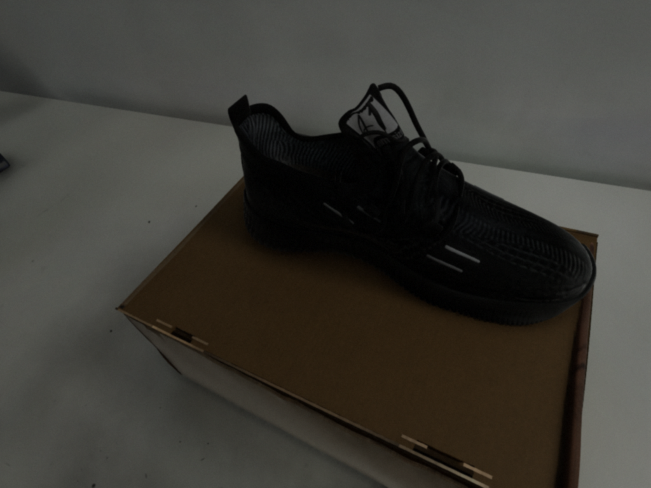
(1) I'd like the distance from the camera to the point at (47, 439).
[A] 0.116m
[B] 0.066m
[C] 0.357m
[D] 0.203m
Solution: [C] 0.357m
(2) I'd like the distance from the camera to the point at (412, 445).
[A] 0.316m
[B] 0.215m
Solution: [B] 0.215m
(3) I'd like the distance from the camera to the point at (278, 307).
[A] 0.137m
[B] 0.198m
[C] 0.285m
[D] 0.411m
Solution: [C] 0.285m
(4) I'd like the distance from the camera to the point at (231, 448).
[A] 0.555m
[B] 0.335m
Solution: [B] 0.335m
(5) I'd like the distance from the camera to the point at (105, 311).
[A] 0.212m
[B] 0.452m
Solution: [B] 0.452m
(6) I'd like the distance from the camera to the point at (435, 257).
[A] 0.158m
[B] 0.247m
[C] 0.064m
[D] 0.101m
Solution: [B] 0.247m
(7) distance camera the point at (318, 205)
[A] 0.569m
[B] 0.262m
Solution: [B] 0.262m
